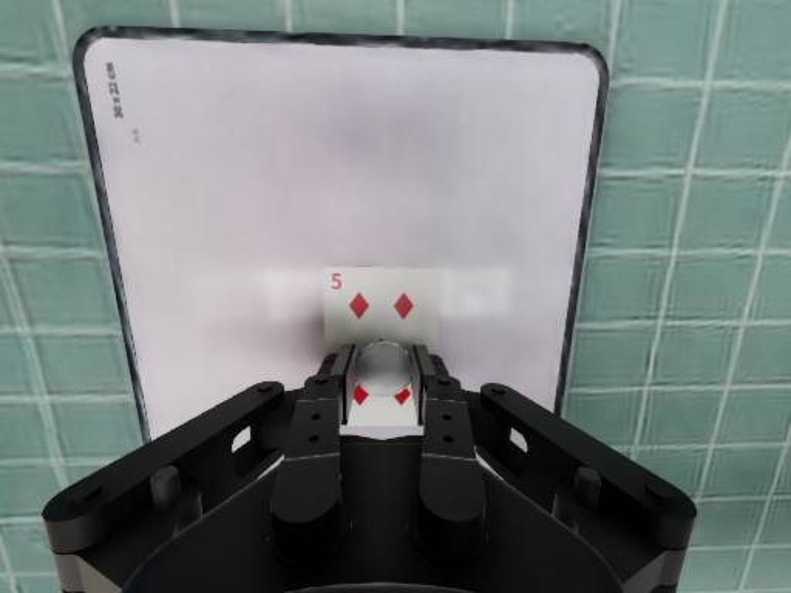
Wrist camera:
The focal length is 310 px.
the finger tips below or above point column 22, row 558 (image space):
above
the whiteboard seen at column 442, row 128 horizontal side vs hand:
right
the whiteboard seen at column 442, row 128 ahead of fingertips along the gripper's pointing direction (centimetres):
0.9
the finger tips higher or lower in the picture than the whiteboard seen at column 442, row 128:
lower
